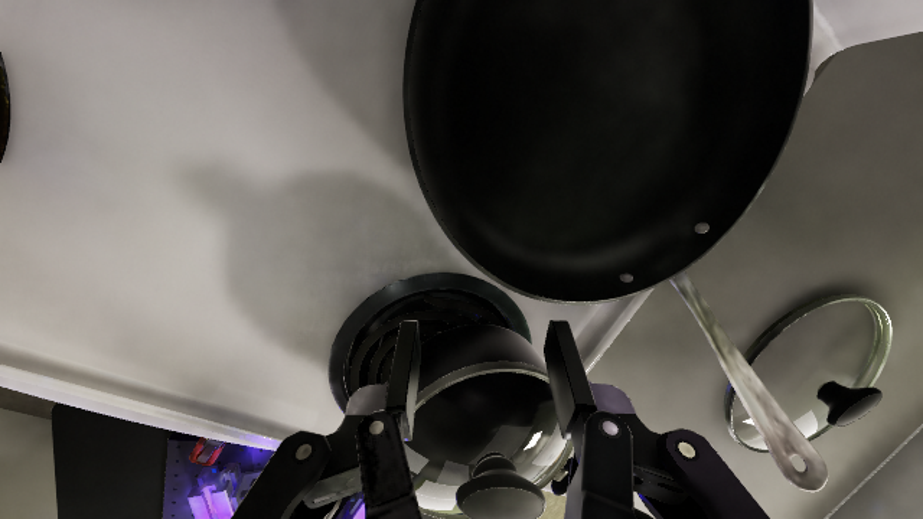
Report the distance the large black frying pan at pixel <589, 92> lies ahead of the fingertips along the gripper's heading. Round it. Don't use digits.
eighteen centimetres
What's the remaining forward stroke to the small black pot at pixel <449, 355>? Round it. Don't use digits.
seven centimetres
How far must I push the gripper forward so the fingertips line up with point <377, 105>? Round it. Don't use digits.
sixteen centimetres
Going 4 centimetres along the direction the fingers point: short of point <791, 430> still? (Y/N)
Y
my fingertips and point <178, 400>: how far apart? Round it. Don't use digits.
twenty-nine centimetres
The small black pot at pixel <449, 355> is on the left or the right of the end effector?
left
